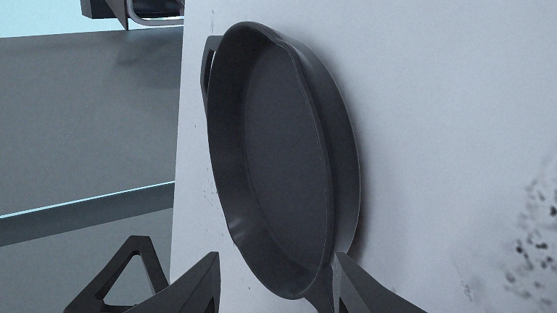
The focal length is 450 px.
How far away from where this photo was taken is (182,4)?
6.388 feet

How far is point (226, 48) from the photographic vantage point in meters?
0.396

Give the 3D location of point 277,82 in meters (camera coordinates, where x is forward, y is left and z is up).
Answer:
(0.379, 0.001, 0.061)

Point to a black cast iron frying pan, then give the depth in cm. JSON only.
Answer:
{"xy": [277, 161], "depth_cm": 40.5}

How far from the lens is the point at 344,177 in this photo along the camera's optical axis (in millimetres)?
284

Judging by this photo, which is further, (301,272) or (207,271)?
(301,272)

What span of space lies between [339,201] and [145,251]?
139mm

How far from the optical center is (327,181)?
272 millimetres

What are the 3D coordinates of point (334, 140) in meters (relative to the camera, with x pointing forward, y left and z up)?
(0.279, -0.035, 0.010)

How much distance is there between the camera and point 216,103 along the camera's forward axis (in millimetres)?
448

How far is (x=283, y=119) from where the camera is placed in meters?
0.381

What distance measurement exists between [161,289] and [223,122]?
210 mm

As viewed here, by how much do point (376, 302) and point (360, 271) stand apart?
0.022m

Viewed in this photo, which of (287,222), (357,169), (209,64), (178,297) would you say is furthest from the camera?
(209,64)

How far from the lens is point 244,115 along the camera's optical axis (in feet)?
1.486

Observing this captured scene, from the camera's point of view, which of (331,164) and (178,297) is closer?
(178,297)

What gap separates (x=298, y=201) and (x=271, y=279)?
7.4 cm

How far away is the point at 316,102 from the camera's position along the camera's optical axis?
0.909 feet
